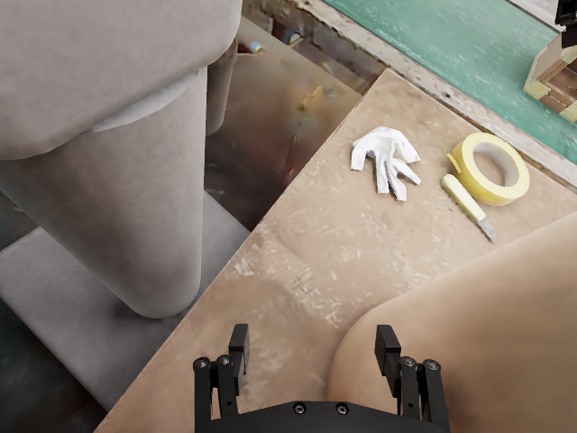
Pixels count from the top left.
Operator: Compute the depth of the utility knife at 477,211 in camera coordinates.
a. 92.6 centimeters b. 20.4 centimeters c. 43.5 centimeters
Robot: c
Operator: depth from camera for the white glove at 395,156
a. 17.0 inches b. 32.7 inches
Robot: a
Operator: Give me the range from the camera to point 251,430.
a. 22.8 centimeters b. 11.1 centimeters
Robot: b
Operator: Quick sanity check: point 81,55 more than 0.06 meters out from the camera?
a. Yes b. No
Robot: a
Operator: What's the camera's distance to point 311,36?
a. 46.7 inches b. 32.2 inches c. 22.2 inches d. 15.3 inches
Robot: c
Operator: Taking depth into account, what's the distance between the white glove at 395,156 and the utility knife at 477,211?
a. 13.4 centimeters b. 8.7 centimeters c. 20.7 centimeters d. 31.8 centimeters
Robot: a
